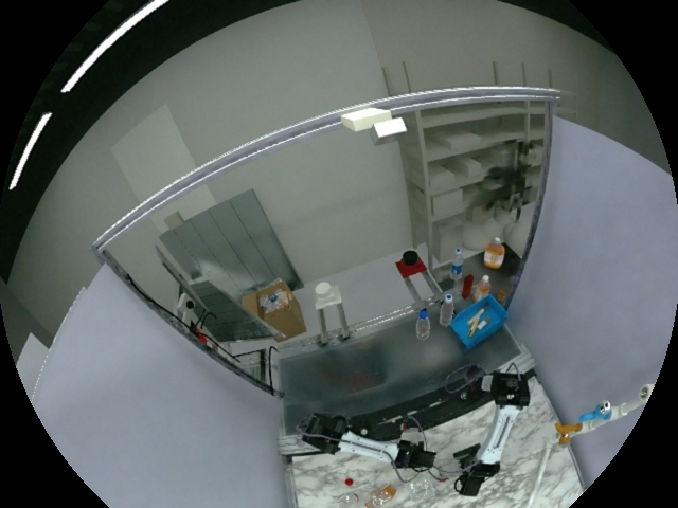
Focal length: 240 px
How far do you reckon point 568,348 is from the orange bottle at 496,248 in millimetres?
687
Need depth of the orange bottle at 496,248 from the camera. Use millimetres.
1086
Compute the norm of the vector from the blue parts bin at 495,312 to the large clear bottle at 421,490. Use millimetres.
846
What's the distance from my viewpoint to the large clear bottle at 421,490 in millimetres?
511
